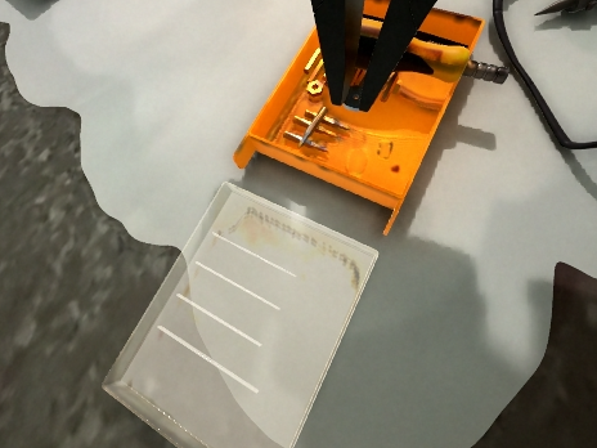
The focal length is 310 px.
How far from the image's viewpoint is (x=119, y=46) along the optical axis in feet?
0.708

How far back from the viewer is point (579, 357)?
0.135m

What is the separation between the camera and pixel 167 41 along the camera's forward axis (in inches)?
8.31

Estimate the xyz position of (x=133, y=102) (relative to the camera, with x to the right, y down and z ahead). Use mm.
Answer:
(-111, -82, 200)

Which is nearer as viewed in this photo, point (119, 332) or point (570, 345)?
point (570, 345)

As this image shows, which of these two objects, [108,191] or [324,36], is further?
[108,191]

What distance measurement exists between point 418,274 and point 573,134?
0.354 ft

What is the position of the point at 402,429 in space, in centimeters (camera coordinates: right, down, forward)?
(4.2, 8.3, 13.5)

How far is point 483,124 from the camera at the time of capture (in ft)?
0.544

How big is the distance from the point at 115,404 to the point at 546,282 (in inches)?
8.12

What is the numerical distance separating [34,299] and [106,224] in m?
0.054

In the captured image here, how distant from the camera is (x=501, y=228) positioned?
0.151m

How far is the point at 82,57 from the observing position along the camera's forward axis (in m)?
0.217

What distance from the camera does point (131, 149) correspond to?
190mm

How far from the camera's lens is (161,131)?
0.625 feet

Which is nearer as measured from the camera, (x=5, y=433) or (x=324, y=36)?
(x=324, y=36)

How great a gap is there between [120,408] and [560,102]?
270mm
